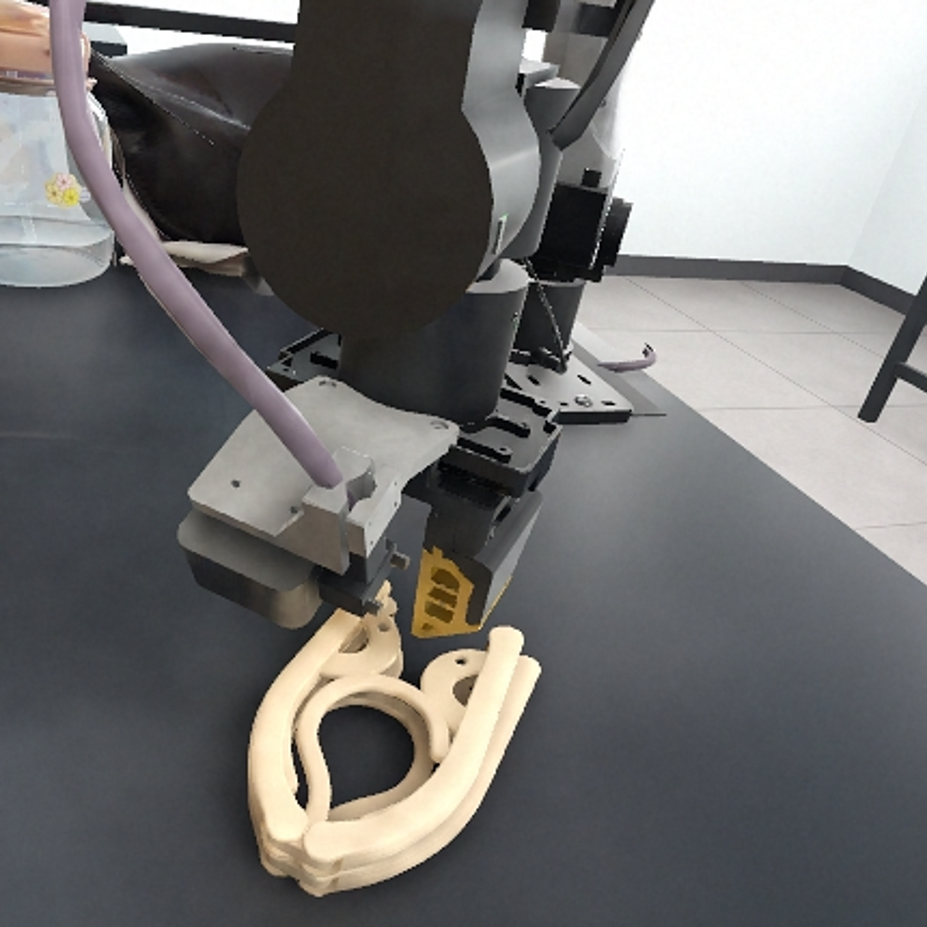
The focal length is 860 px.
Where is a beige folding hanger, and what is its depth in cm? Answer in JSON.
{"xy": [337, 850], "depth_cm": 24.3}
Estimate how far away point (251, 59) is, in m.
0.71
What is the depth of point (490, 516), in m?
0.27
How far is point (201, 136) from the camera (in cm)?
66.5
